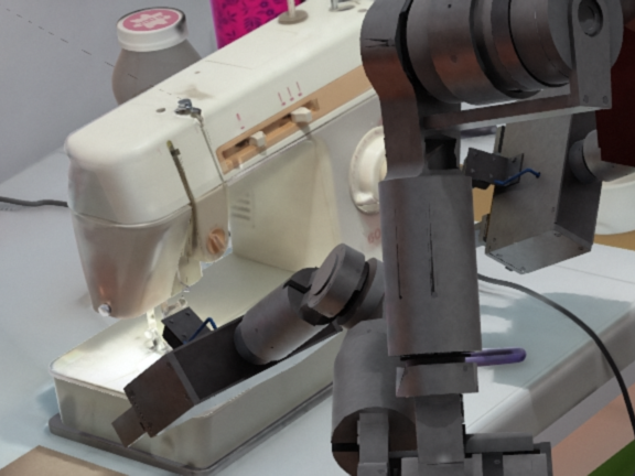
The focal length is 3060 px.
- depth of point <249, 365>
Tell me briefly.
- Point <249, 365> sits about 224 cm away.
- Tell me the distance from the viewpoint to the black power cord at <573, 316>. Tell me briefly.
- Around 266 cm.
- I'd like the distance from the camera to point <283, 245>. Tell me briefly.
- Depth: 267 cm.
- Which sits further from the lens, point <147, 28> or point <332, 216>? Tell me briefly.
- That's point <147, 28>.
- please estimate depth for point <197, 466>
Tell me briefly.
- Looks like 250 cm.
